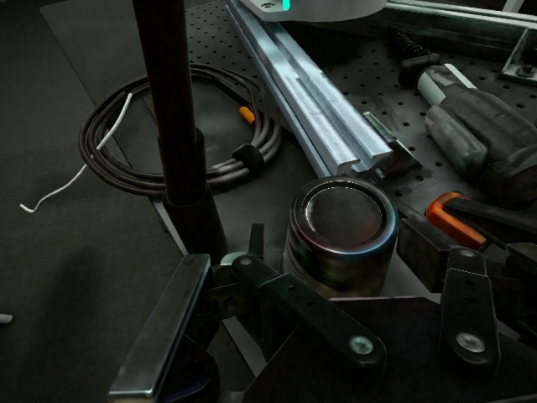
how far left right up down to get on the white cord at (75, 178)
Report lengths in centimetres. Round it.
22 cm left and 0 cm up.

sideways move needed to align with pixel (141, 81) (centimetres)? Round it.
Around 19 cm left.

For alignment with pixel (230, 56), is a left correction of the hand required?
yes

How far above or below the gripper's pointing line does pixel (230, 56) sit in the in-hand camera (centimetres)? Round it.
Pixel (230, 56) is 13 cm up.

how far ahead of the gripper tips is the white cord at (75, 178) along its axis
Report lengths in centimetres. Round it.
12 cm in the pointing direction.

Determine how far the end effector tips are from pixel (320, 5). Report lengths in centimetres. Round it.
It's 27 cm.

